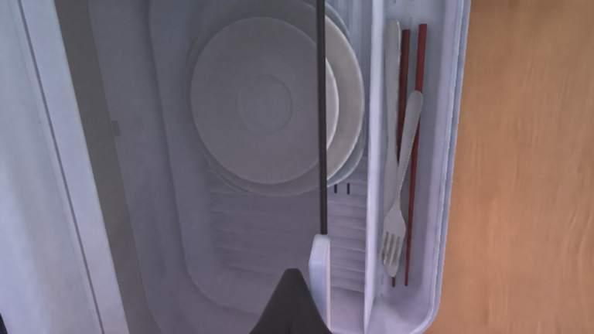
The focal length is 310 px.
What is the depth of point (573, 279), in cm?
30.0
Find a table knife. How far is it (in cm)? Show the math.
Location: (390, 63)
Edge pixels: (391, 207), (392, 19)
Span in pixels = √((392 − 391)² + (207 − 19)²) = 188 px
True span ≈ 16.8 cm
Depth = focal length × true span / span in pixels = 310 × 16.8 / 188 = 27.7 cm
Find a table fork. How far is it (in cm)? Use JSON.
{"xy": [394, 218], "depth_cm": 29.7}
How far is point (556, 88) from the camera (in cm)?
26.5
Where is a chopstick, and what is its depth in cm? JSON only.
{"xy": [415, 150], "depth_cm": 27.8}
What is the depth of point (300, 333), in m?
0.06
